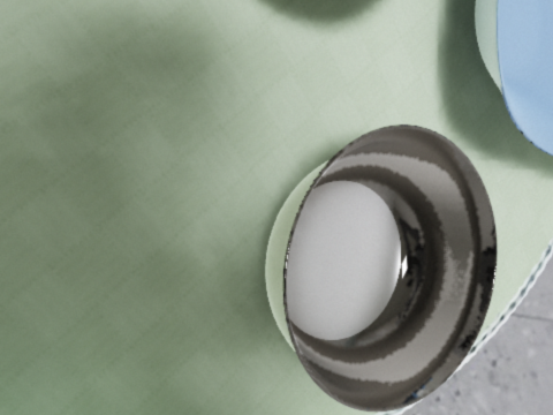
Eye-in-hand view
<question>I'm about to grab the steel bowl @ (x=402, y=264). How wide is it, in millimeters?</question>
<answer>That'd be about 123 mm.</answer>
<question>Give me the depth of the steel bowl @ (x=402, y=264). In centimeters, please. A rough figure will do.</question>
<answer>Estimated at 29 cm.</answer>
